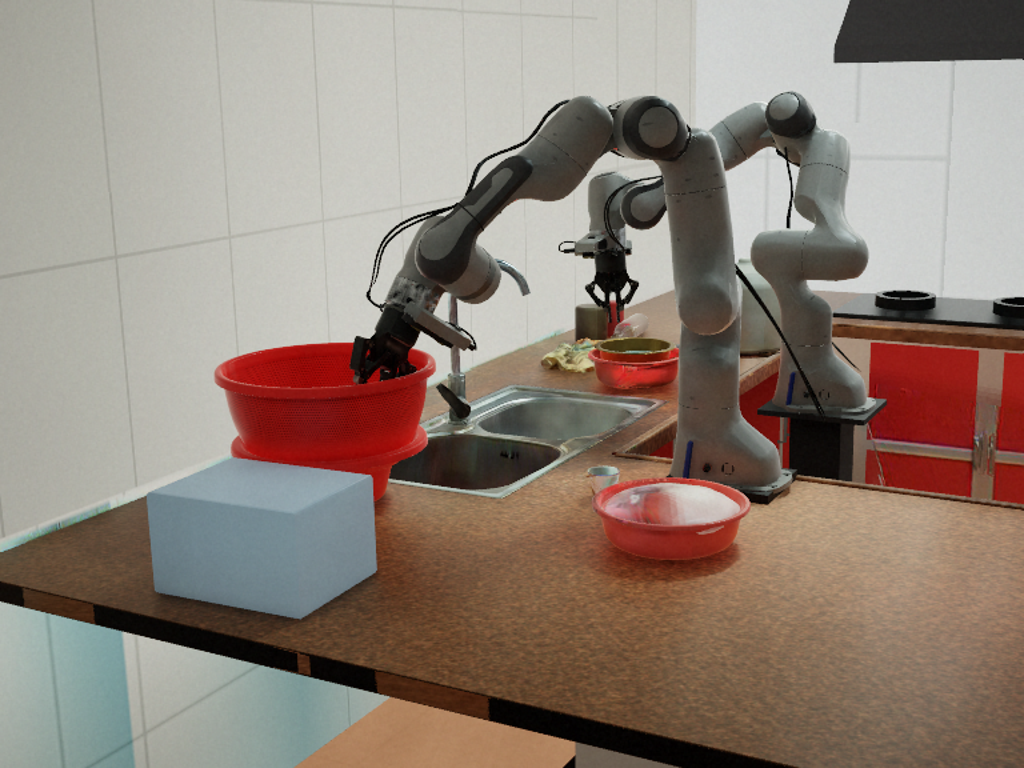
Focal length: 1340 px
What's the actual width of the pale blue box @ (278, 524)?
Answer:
0.34 meters
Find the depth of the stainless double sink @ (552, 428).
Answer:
3.18 meters
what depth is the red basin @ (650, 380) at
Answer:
3.17 meters
